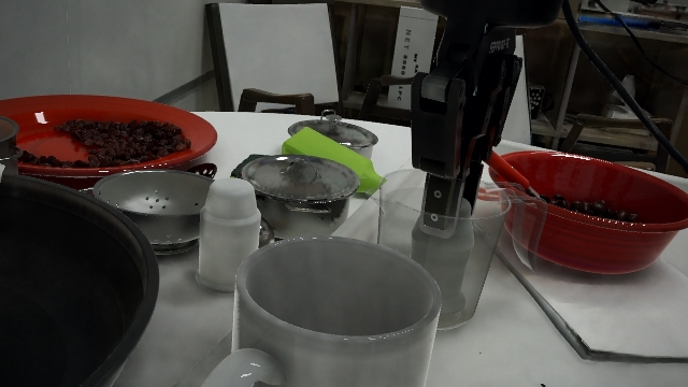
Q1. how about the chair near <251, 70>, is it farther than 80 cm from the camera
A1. Yes

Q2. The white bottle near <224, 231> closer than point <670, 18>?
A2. Yes

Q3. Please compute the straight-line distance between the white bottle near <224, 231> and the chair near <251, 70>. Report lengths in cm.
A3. 143.7 cm

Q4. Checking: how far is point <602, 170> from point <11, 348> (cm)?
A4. 49.0 cm

